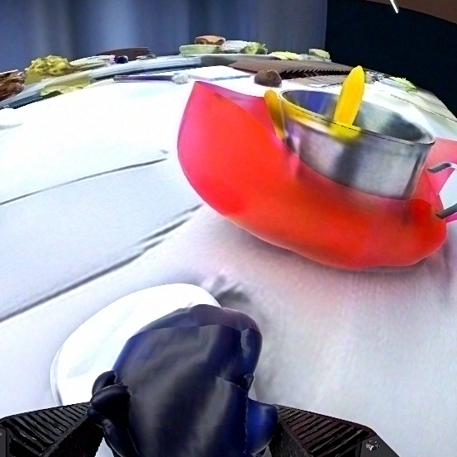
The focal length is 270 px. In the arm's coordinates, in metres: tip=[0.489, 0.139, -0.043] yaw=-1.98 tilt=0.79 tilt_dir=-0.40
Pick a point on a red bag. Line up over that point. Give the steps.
Red bag: at (212, 145)
Going straight down, the gripper lands at: (186, 411)
Gap right in the image ≈ 0.017 m
Gap up in the image ≈ 0.154 m
Image right, in the arm's axes = (cos(yaw), sin(yaw)) = (cos(-1.98), sin(-1.98)) = (-0.398, -0.917)
Image up, in the arm's axes = (-sin(yaw), cos(yaw)) = (0.917, -0.398)
Move = gap right × image right + gap up × image up = 0.017 × (-0.398, -0.917) + 0.154 × (0.917, -0.398) = (0.134, -0.077) m
Goal = tip + move = (0.489, 0.139) + (0.134, -0.077) = (0.623, 0.062) m
Length of the move = √(0.134² + (-0.077)²) = 0.155 m
Lined up before moving (within 0.02 m)? 0.155 ≥ 0.02, so no
